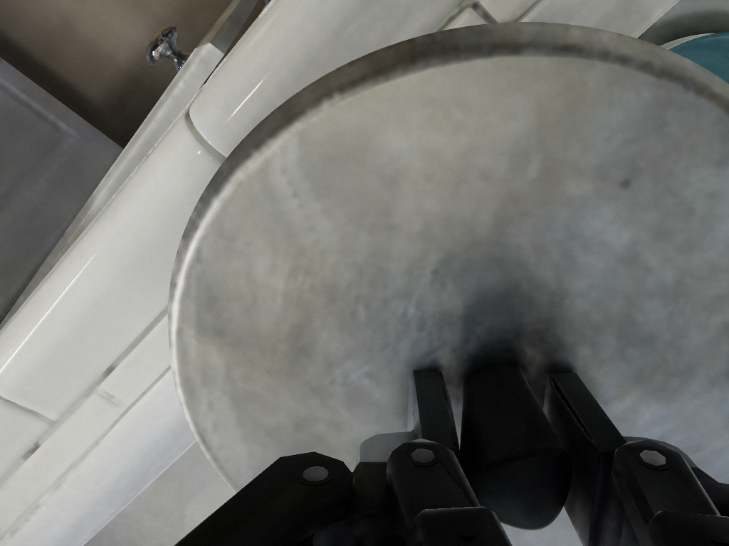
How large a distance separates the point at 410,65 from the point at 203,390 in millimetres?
90

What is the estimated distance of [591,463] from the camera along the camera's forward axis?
0.13 metres

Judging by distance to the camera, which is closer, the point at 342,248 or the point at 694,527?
the point at 694,527

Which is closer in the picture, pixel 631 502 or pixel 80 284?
pixel 631 502

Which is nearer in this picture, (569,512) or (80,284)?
(569,512)

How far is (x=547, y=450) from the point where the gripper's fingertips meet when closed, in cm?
3.4

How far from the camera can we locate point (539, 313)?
157 mm

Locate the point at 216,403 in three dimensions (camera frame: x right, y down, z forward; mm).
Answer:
(-36, 31, 174)

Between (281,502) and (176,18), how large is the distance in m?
1.13

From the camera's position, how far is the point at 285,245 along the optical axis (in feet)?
0.49

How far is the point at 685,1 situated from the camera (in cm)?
42.5

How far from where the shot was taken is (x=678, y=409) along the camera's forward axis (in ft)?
0.56

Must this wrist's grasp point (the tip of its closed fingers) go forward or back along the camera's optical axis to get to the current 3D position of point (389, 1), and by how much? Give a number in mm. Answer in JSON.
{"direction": "forward", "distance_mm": 63}

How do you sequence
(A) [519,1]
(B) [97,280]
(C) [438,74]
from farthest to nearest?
(B) [97,280] → (A) [519,1] → (C) [438,74]

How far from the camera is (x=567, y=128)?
13.8 centimetres

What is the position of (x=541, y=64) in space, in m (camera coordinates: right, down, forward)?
(0.033, -0.038, 0.133)

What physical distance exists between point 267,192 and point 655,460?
0.286 feet

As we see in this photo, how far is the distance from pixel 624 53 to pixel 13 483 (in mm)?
337

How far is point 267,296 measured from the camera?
6.18 inches

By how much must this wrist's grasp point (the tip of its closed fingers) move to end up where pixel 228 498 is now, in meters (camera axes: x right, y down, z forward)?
(-0.151, 0.169, 0.474)

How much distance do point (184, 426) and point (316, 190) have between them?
0.22 meters

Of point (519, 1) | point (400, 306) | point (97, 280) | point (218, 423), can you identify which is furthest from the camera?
point (97, 280)

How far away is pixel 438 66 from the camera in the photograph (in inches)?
5.24

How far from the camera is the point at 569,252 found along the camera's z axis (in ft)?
0.49

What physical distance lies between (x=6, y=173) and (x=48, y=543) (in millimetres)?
635

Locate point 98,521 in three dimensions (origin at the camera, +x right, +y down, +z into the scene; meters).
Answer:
(-0.135, 0.127, 0.367)

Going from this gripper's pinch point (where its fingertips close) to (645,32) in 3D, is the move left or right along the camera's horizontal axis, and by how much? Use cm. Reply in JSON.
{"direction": "right", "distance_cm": 14.0}
